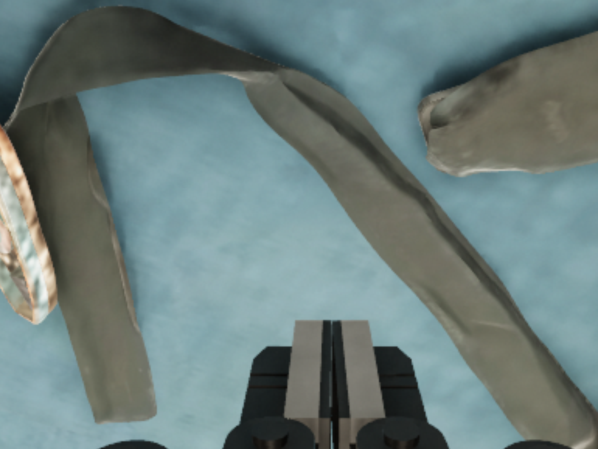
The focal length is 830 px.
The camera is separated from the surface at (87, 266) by 28.7 cm.
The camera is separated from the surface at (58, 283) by 28.9 cm.
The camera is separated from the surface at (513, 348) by 30.3 cm.
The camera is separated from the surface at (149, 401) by 32.2 cm.
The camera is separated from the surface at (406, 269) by 28.8 cm.
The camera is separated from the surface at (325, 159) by 26.3 cm.
